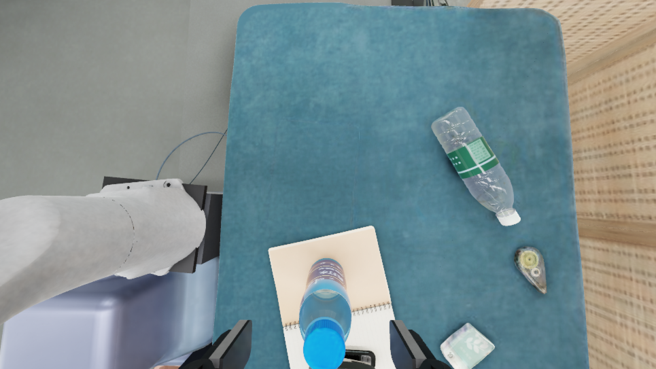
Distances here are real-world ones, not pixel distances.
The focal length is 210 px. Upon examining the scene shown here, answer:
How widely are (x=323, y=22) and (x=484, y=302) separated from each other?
2.168ft

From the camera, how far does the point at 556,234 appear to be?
0.426 m

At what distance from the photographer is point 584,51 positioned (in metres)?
0.670

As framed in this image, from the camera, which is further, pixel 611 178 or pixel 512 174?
pixel 611 178

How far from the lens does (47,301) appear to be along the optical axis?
400mm

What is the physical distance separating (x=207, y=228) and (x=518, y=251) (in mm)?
614

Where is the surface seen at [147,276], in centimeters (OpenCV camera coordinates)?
(-41.5, 21.1, 50.0)

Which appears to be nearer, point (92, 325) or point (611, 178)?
point (92, 325)

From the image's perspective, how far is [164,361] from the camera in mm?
543

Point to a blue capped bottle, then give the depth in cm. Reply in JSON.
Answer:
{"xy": [328, 291], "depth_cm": 26.9}

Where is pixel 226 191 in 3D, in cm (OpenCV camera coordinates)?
(-20.5, 1.3, 43.5)

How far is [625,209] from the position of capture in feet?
1.798

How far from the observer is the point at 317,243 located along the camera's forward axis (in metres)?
0.422

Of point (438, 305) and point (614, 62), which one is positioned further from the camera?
point (614, 62)

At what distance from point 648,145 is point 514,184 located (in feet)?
1.411

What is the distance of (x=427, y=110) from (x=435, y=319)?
41.5 centimetres

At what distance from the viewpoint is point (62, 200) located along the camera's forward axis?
0.777ft

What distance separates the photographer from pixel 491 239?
0.426 m
